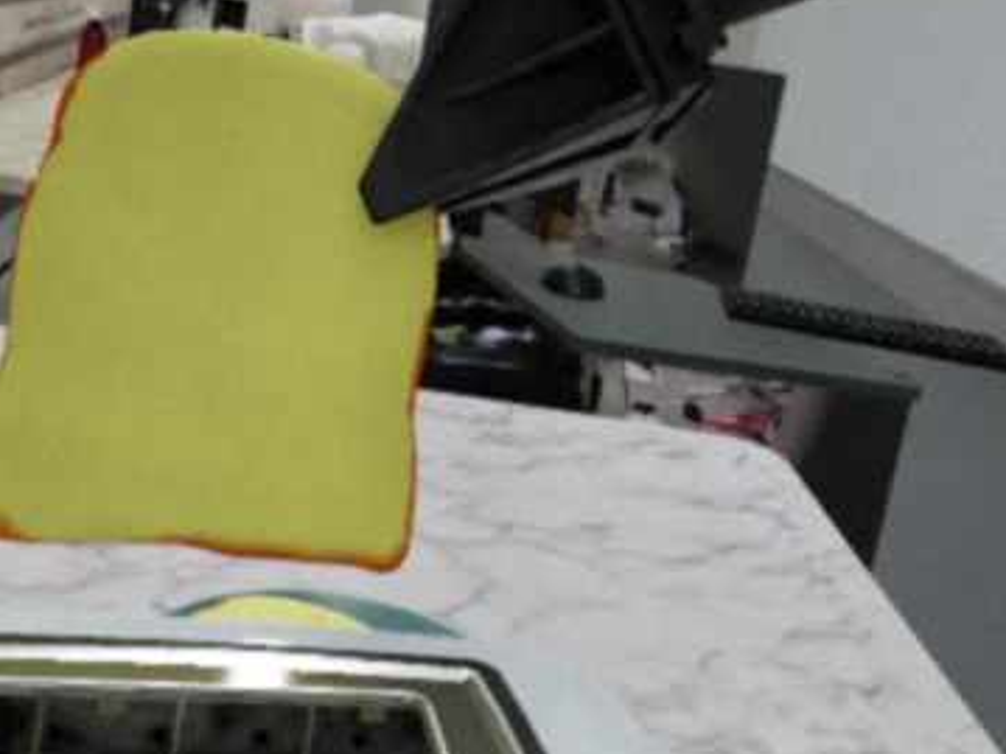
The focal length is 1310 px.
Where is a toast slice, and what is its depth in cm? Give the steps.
Location: (250, 287)
Edge pixels: (181, 546), (231, 33)
Size in the image = sqrt((231 - 181)**2 + (546 - 33)**2) = 515 px
Actual size ~ 13.0 cm
Distance = focal length * actual size / size in the image = 1310 * 13.0 / 515 = 33.1 cm
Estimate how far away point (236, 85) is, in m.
0.343
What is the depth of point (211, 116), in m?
0.340
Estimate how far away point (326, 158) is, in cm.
34.1
